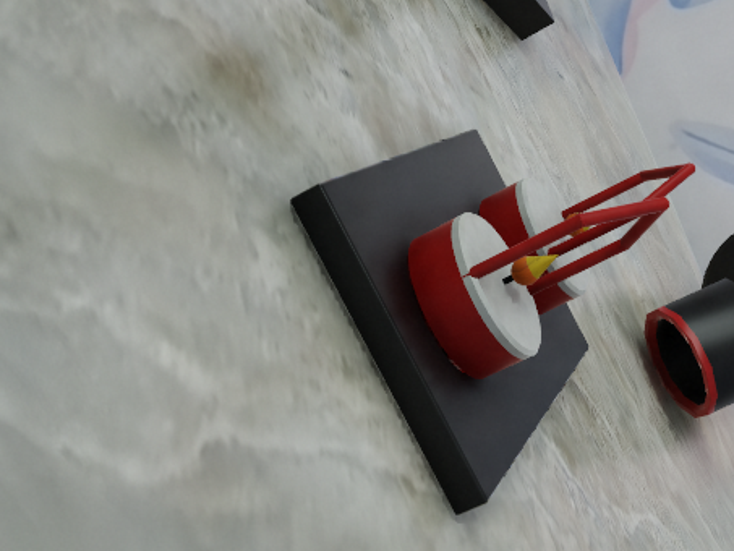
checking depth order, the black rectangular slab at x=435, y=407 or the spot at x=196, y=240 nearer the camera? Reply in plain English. Of the black rectangular slab at x=435, y=407 and the spot at x=196, y=240, the shallower in depth is the spot at x=196, y=240.
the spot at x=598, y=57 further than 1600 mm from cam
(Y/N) N.
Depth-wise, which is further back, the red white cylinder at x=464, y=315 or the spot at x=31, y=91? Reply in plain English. Of the red white cylinder at x=464, y=315 and the spot at x=31, y=91, the more remote from the camera is the red white cylinder at x=464, y=315.
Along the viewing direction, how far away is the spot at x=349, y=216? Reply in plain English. Measured from the camera, the spot at x=349, y=216 is 287 mm away.
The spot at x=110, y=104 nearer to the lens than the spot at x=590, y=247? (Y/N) Y.
